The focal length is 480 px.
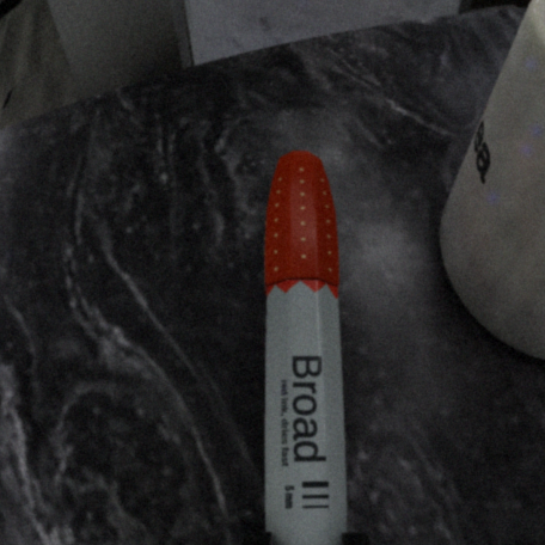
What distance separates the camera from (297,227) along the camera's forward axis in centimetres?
13.7

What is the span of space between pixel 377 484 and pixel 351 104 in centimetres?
18.3

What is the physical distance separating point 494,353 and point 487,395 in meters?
0.02

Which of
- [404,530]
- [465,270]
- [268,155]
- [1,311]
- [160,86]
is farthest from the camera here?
[160,86]

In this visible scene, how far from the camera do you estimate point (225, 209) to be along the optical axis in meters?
0.20

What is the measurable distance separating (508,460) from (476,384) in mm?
30

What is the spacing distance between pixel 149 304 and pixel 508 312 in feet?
0.43

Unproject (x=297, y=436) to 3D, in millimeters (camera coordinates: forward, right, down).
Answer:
(109, 5, 39)

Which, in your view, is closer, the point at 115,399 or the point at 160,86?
the point at 115,399

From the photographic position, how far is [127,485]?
0.477 feet

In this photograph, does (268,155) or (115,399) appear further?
(268,155)

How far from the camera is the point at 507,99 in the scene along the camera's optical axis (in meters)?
0.12

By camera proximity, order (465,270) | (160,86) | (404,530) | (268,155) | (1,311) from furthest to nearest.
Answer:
(160,86) > (268,155) > (1,311) > (465,270) > (404,530)

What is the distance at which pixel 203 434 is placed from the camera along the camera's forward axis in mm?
154

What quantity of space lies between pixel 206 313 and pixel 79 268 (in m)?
0.06

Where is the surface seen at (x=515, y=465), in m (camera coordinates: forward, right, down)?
(0.139, 0.081, 0.068)

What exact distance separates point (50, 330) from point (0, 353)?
0.082 feet

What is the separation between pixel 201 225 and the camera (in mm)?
199

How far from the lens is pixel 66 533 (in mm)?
136

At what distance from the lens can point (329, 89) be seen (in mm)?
242

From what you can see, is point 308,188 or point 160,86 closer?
point 308,188

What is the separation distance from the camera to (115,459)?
5.92 inches

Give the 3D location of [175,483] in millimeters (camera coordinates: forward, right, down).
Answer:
(146, -33, 70)
